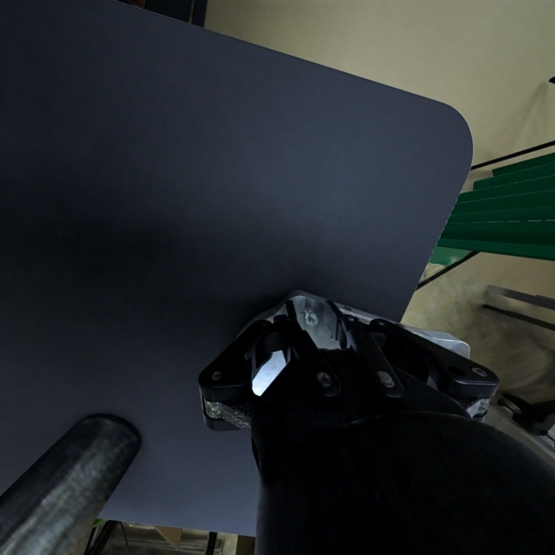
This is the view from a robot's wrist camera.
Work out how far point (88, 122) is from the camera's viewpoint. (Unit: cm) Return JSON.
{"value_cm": 15}
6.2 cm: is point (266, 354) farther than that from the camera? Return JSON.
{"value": true}
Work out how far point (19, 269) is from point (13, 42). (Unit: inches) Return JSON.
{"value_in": 8}
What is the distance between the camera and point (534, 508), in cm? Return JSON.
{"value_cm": 2}
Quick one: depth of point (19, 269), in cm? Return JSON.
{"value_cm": 18}
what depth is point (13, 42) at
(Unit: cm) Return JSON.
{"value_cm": 14}
